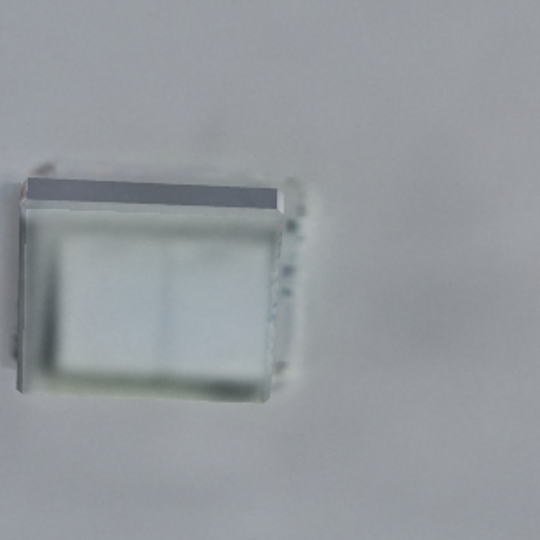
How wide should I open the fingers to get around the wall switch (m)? 0.08 m.
